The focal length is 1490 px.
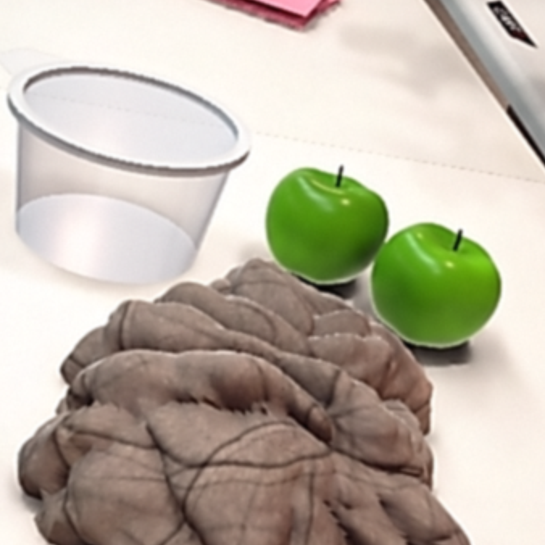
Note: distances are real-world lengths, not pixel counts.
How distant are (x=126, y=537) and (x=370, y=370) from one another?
0.166 metres

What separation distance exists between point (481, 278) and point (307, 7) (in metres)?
0.613

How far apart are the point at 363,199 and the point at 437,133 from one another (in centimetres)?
36.1

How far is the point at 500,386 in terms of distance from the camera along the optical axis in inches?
35.98

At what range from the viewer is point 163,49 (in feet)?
4.252

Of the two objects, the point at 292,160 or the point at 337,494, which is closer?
the point at 337,494

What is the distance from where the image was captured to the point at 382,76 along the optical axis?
138.0 cm

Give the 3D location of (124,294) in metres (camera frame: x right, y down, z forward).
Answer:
(-0.088, 0.013, 0.901)

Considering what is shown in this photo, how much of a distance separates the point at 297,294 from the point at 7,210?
0.253 meters

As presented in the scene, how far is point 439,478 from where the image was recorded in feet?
2.641

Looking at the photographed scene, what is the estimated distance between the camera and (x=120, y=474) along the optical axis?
66.6 cm

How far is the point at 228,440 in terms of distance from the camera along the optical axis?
669mm

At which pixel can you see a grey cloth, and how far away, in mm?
(249, 378), 690 mm

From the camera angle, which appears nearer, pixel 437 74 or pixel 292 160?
pixel 292 160

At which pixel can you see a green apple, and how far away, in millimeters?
(331, 236), 930 millimeters

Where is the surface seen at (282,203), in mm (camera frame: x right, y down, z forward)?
(7, -43, 941)

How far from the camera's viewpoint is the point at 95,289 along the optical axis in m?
0.898

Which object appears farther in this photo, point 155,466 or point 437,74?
point 437,74

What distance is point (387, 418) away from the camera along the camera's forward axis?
0.700 metres
